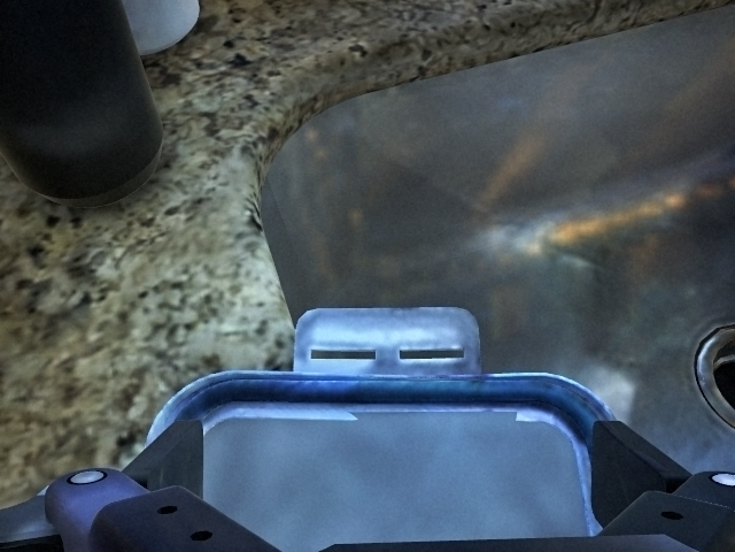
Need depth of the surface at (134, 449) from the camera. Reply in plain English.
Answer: I'd estimate 253 millimeters.
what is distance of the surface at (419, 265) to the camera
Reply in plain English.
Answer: Looks like 573 millimeters.
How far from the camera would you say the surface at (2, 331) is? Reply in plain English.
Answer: It's about 281 millimeters away.
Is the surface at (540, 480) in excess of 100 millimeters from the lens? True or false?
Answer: True.
